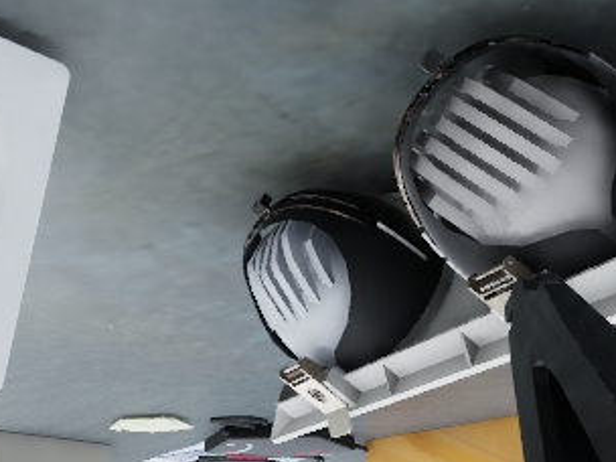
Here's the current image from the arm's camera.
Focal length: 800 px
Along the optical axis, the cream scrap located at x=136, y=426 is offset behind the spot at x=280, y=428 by 48.3 centimeters.
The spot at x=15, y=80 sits 30.0 centimeters from the camera.
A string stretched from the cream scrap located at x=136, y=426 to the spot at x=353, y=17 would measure 71.7 centimeters.
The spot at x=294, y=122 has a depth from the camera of 38.2 centimeters.
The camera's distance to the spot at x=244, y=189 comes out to 44.0 centimeters.
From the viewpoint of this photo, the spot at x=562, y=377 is 11.2 centimeters away.
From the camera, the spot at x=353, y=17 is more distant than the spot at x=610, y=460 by 21.8 centimeters.
